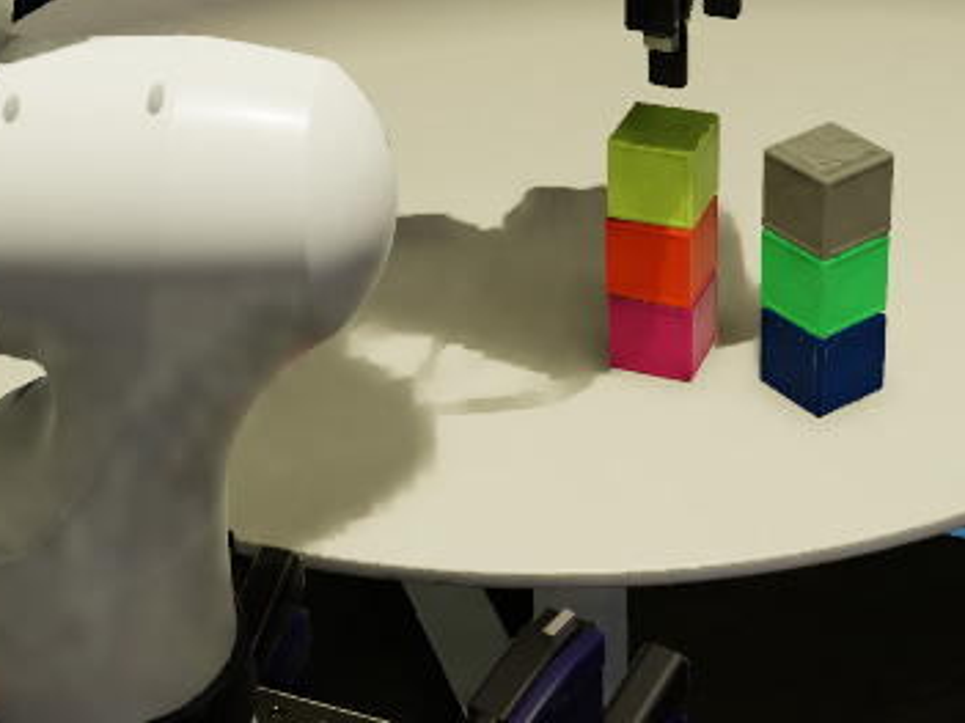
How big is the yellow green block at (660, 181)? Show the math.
Real size ≈ 7.1 cm
Edges: (654, 224), (672, 107)
Apparent size = √((672 - 654)² + (224 - 107)²) = 118 px
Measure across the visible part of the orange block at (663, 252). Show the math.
Real size ≈ 7.1 cm
Edges: (604, 252), (717, 252)
Apparent size = 717 - 604 = 113 px
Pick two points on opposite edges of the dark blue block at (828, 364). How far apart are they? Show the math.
Real size ≈ 7.3 cm
Edges: (759, 361), (884, 367)
Apparent size = √((884 - 759)² + (367 - 361)²) = 125 px
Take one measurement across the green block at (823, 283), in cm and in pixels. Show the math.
Real size ≈ 7.1 cm
Edges: (761, 281), (887, 287)
Apparent size = √((887 - 761)² + (287 - 281)²) = 126 px
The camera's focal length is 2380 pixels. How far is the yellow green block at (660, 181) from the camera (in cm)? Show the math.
Depth = focal length · real size / apparent size = 2380 · 7.1 / 118 = 143.2 cm
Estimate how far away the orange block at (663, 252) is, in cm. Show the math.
Depth = focal length · real size / apparent size = 2380 · 7.1 / 113 = 149.5 cm
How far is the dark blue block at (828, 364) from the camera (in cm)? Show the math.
Depth = focal length · real size / apparent size = 2380 · 7.3 / 125 = 139.0 cm
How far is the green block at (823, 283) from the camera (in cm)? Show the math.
Depth = focal length · real size / apparent size = 2380 · 7.1 / 126 = 134.1 cm
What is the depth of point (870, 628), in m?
2.31
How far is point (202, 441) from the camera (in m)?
0.81
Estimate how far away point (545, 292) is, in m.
1.54
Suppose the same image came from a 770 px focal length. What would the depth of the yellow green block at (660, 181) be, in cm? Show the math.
Depth = focal length · real size / apparent size = 770 · 7.1 / 118 = 46.3 cm
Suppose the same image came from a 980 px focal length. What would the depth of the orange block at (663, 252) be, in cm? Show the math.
Depth = focal length · real size / apparent size = 980 · 7.1 / 113 = 61.6 cm
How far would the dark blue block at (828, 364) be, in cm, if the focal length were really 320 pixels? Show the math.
Depth = focal length · real size / apparent size = 320 · 7.3 / 125 = 18.7 cm
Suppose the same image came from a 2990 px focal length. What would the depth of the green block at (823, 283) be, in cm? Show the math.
Depth = focal length · real size / apparent size = 2990 · 7.1 / 126 = 168.5 cm
